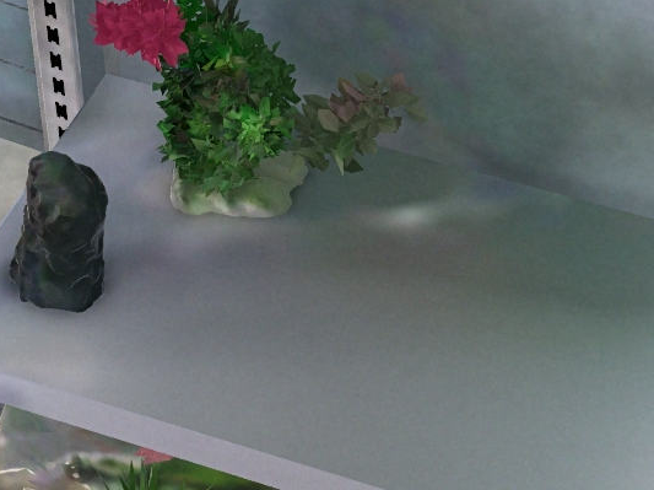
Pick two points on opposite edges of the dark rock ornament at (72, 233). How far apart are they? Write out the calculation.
Actual span ≈ 5.5 cm
Endpoints: (22, 225), (103, 238)
Span in pixels = √((103 - 22)² + (238 - 225)²) = 82 px
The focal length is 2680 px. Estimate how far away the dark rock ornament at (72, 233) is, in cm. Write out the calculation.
Distance from the camera = focal length × actual span / span in pixels = 2680 × 5.5 / 82 = 179.8 cm
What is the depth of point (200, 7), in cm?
180.1
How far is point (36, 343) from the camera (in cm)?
177.7
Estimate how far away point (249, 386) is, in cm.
174.4
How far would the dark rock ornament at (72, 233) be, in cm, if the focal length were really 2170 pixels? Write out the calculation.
Distance from the camera = focal length × actual span / span in pixels = 2170 × 5.5 / 82 = 145.5 cm
